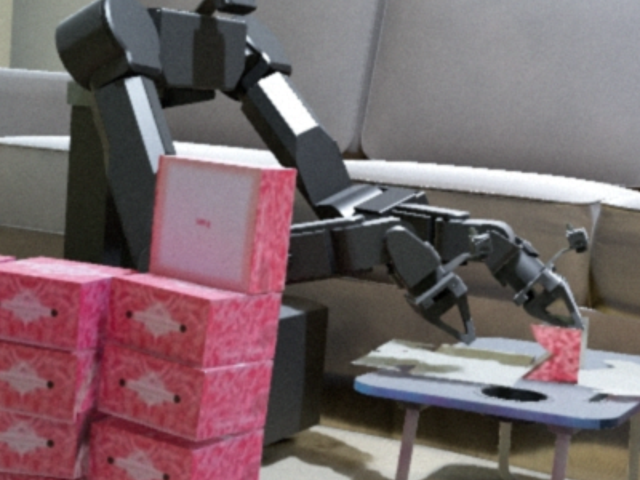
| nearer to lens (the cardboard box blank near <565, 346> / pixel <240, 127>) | The cardboard box blank near <565, 346> |
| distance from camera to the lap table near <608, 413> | 1.68 metres |
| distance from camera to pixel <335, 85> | 3.05 metres |
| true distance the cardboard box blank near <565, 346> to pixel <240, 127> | 1.46 metres |
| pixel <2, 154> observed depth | 2.78 metres |
